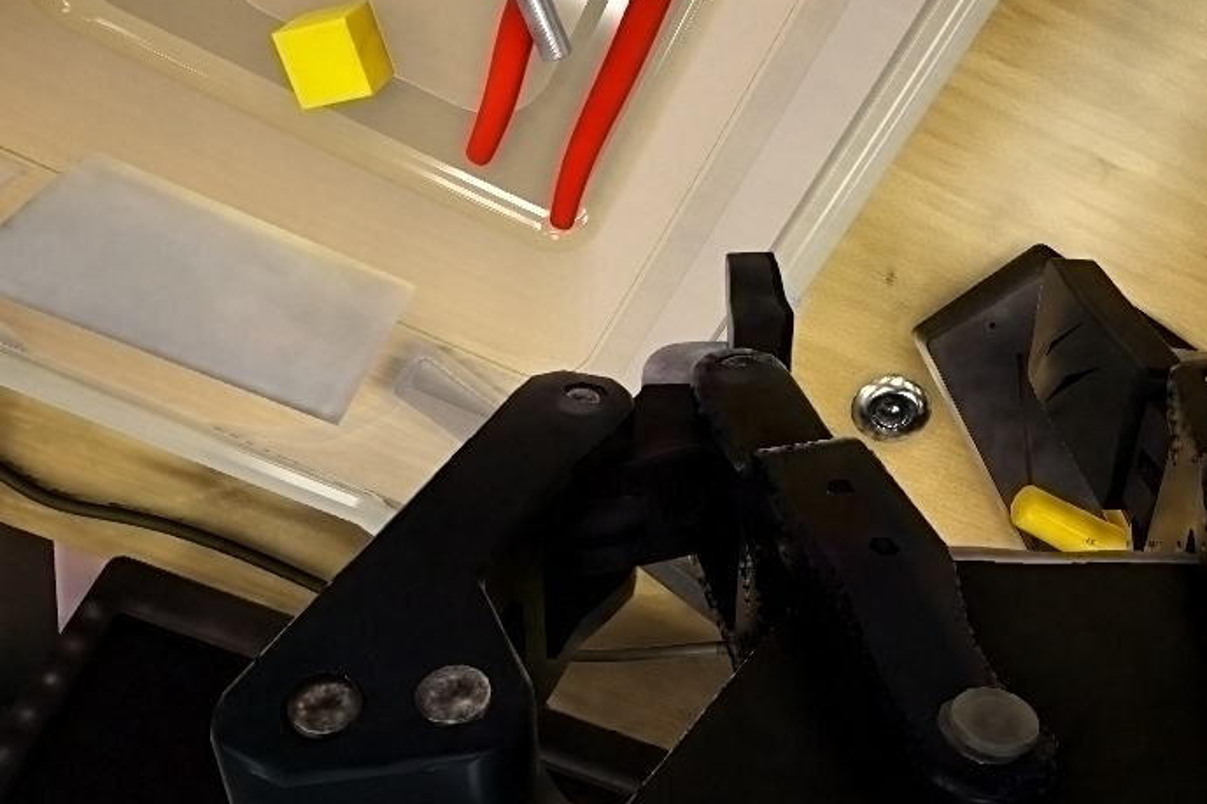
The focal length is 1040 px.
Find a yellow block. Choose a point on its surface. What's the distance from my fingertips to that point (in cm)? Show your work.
Where the fingertips would meet: at (903, 303), depth ≈ 16.8 cm
Yellow block: at (340, 67), depth ≈ 33.1 cm
Ahead = object depth − fingertip depth = 33.1 − 16.8 = 16.3 cm
Right of the fingertips ≈ -14.2 cm
Down from the fingertips ≈ -7.9 cm
Total distance = √(ahead² + right² + down²) = √(16.3² + (-14.2)² + (-7.9)²) = 23.0 cm
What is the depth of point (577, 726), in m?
0.405
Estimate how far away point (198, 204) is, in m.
0.315
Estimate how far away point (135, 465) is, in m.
0.456
